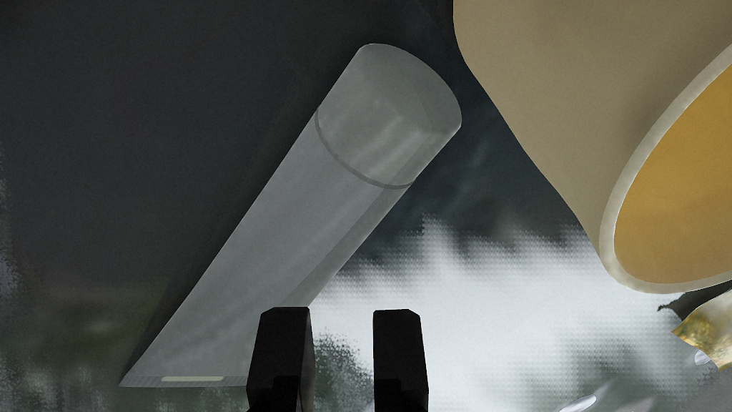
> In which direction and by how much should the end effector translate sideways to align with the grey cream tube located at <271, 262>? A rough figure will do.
left by 0.02m
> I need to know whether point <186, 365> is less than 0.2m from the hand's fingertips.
yes
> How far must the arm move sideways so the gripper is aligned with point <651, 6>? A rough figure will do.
right by 0.06m
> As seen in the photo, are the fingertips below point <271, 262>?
yes
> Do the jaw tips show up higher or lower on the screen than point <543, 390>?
higher
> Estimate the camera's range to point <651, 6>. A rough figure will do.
0.13m
